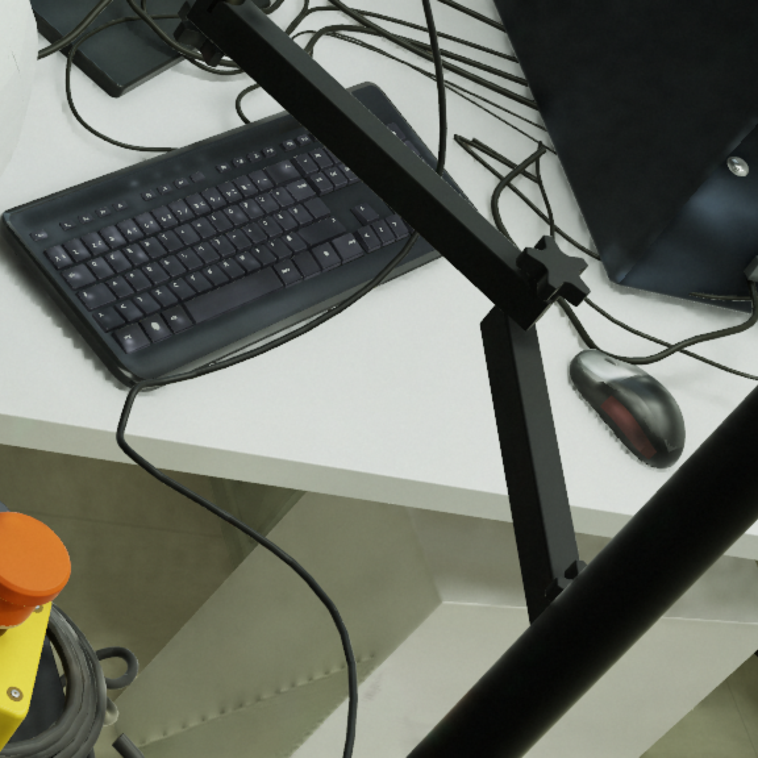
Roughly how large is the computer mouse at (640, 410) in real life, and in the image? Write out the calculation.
True size ≈ 11.6 cm
Endpoints: (587, 348), (679, 457)
Apparent size = sqrt((679 - 587)^2 + (457 - 348)^2) = 143 px
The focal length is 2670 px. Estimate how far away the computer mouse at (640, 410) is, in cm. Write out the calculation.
Distance = focal length * true size / apparent size = 2670 * 11.6 / 143 = 216.6 cm
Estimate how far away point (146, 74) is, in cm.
204.5
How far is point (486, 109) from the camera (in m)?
2.30
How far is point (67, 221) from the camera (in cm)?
185.8
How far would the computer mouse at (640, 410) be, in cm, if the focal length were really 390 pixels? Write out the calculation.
Distance = focal length * true size / apparent size = 390 * 11.6 / 143 = 31.6 cm
